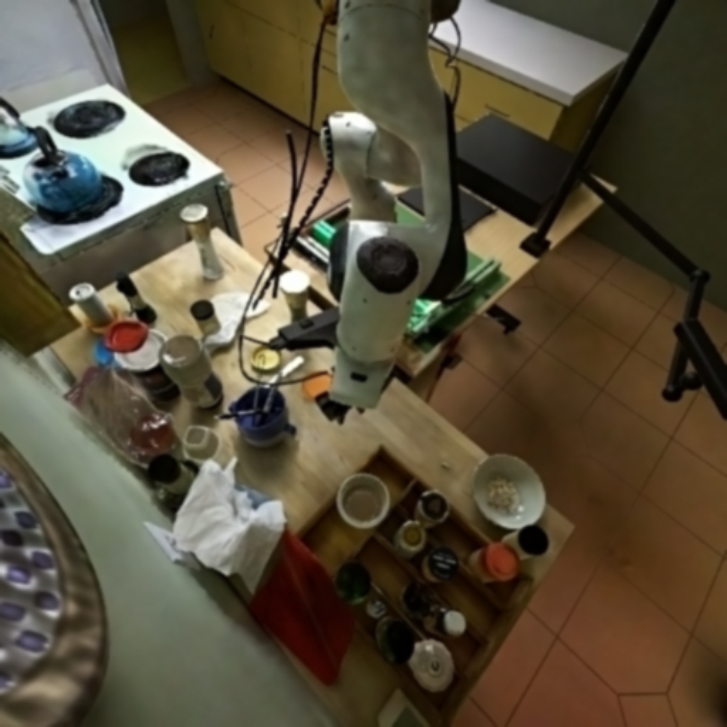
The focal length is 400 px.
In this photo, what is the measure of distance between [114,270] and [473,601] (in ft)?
4.379

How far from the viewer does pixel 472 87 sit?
6.457ft

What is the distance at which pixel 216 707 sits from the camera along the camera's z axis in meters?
0.297

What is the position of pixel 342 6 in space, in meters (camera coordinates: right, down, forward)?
(-0.023, -0.406, 0.459)

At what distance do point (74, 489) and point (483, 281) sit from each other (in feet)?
3.486

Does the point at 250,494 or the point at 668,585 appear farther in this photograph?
the point at 668,585

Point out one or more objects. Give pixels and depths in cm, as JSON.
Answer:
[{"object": "clear food storage container", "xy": [365, 494], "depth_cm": 79.9}, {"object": "white paper tissue", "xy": [229, 550], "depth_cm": 54.7}, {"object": "tall clear plastic jar", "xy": [185, 354], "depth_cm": 74.2}, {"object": "plastic bag", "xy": [144, 440], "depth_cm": 76.2}]

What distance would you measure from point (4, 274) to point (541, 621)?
1840 millimetres

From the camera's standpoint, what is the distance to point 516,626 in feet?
4.834

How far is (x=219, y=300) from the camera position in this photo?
3.442 feet

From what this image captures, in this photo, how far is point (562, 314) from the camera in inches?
89.31

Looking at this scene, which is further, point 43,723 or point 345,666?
point 345,666

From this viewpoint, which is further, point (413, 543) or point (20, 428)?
point (413, 543)

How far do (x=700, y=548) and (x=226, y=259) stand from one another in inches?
83.30

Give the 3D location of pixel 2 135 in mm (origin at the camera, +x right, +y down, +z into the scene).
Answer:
(-1175, -741, 1312)

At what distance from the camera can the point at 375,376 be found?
0.512 m

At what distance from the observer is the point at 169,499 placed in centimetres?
76.2

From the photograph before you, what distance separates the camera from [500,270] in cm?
123.1
